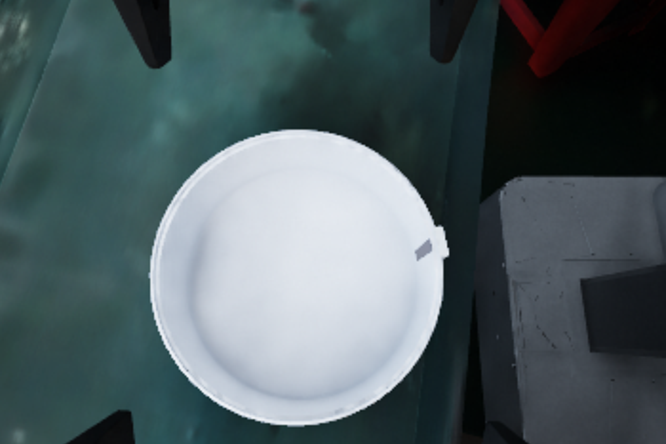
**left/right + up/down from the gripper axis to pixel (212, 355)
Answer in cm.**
7.5 centimetres left / 11.8 centimetres down

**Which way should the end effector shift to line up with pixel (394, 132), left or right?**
right

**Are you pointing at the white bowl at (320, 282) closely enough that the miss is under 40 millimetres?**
no

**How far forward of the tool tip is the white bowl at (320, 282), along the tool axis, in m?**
0.222 metres

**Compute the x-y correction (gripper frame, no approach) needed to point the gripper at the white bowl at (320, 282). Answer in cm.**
0.1 centimetres left / 8.1 centimetres down

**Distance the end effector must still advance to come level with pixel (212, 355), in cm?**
18.4 centimetres

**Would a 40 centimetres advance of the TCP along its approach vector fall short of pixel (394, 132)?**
no

